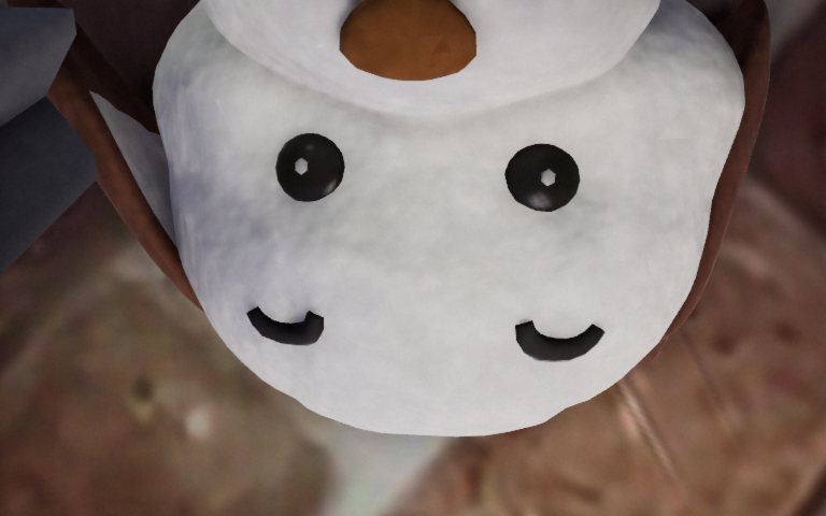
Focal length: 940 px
Q1. Camera distance of the spot at (x=742, y=340), in m? Use a full sentence.
A1. The spot at (x=742, y=340) has a depth from the camera of 0.149 m.

Q2. Camera distance of the spot at (x=769, y=353), in m? Use a full sentence.
A2. The spot at (x=769, y=353) has a depth from the camera of 0.149 m.

Q3. Camera distance of the spot at (x=119, y=353), in m? Use a full sentence.
A3. The spot at (x=119, y=353) has a depth from the camera of 0.154 m.

Q4. Say whether the arm needs to shift left or right to align with the spot at (x=119, y=353). Use a full sentence.
A4. To line up with the spot at (x=119, y=353), the gripper must shift left.

Q5. By how much, and which way, is the spot at (x=769, y=353) off to the side of the gripper, in m? Use a full sentence.
A5. Laterally, the spot at (x=769, y=353) lies away from the gripper tips by 0.050 m to the right.

